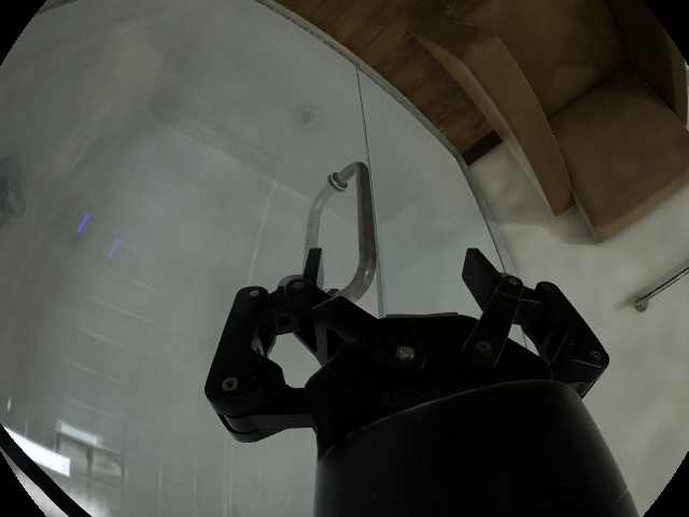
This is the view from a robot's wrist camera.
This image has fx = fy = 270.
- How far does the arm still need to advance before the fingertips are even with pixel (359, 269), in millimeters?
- 76 millimeters
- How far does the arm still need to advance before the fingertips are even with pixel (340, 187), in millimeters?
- 249 millimeters
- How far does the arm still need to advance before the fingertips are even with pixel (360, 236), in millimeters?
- 110 millimeters
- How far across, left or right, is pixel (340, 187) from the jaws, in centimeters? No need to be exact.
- left by 4 centimeters
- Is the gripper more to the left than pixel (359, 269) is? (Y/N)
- N
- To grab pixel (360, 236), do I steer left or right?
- left
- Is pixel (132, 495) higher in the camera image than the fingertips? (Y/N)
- N
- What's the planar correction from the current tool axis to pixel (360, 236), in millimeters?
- left by 15 millimeters, then down by 36 millimeters
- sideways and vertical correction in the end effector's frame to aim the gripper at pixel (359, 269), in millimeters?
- left by 17 millimeters, then down by 57 millimeters
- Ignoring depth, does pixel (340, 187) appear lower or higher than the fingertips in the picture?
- higher
